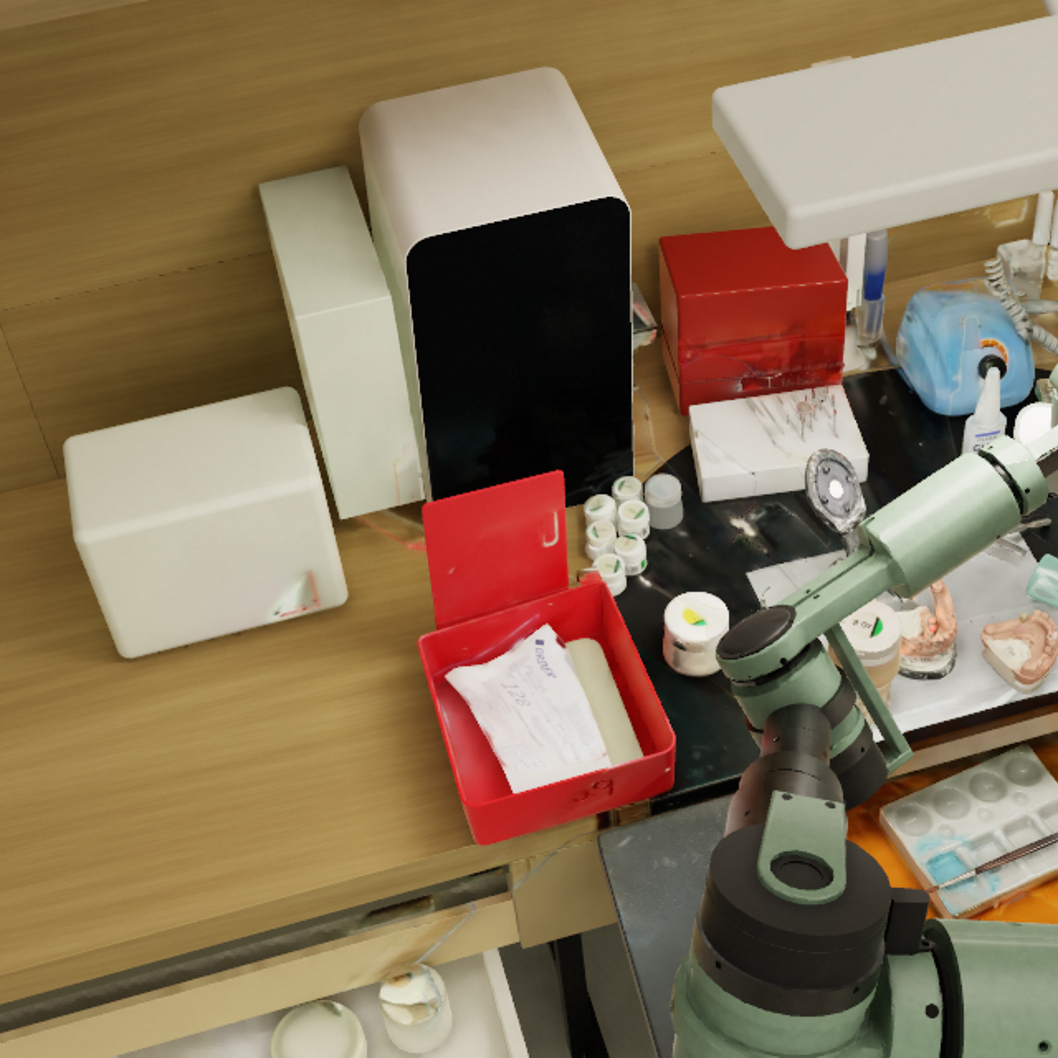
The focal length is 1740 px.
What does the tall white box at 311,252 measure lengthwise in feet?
1.1
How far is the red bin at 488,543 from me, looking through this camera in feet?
4.9
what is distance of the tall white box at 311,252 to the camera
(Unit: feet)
5.1
